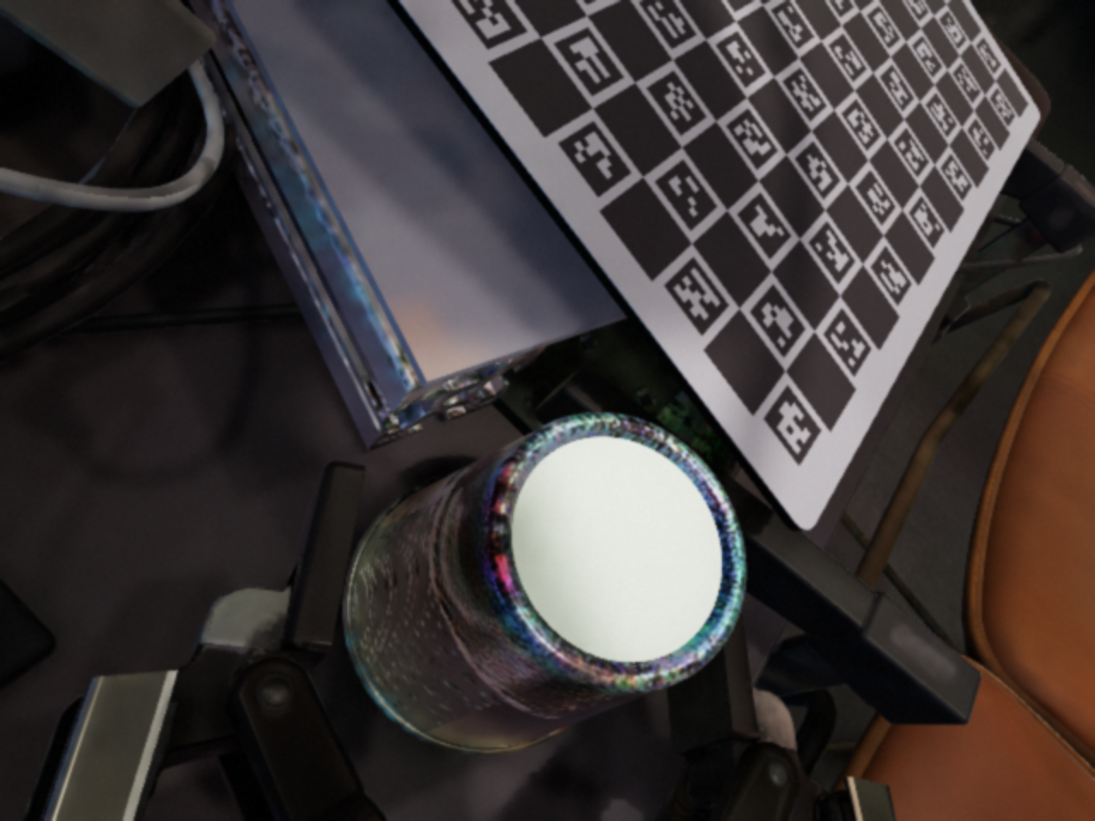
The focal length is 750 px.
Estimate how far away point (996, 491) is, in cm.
35.4
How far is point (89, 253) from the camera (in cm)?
17.5
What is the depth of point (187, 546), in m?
0.169
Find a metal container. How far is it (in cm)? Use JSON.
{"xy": [469, 661], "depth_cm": 14.0}
